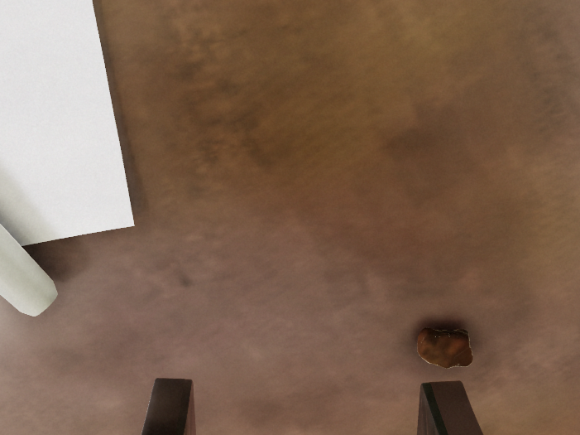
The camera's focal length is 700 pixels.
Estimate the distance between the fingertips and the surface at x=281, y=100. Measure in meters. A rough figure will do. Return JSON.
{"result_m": 0.08}
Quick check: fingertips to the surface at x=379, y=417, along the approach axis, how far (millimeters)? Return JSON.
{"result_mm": 73}
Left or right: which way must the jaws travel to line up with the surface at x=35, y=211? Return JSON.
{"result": "left"}
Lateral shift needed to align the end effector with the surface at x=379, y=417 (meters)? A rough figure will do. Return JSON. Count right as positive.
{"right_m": 0.03}
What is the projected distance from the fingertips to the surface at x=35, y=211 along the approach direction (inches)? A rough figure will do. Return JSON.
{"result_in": 3}
